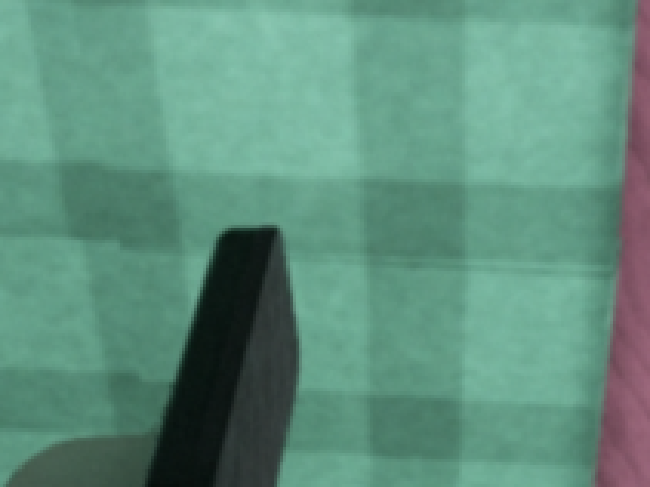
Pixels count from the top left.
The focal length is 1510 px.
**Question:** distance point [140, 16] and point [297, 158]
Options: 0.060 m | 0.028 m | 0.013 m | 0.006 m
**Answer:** 0.028 m

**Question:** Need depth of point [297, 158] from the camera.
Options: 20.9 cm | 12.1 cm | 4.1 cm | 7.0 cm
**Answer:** 20.9 cm

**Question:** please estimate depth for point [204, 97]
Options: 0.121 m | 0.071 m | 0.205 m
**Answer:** 0.205 m

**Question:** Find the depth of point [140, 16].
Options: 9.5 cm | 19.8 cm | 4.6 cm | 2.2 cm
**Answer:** 19.8 cm

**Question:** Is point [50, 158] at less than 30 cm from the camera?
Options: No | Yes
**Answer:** Yes

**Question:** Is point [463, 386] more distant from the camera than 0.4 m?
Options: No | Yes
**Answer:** No

